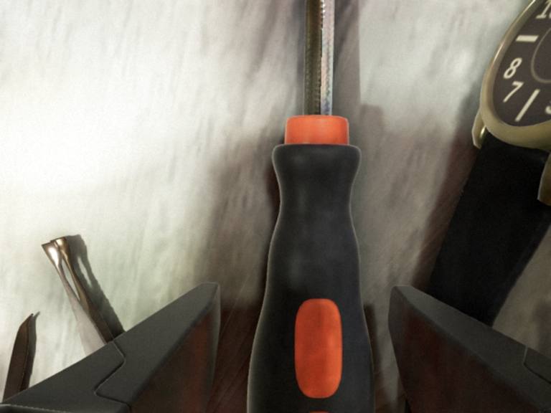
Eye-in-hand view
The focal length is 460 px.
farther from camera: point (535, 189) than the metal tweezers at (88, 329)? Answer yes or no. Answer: no
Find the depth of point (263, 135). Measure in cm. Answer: 11.8cm
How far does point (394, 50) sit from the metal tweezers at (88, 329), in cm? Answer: 10.5cm
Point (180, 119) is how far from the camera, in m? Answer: 0.118m
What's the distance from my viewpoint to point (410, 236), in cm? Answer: 12.2cm
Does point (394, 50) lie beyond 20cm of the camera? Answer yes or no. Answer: no
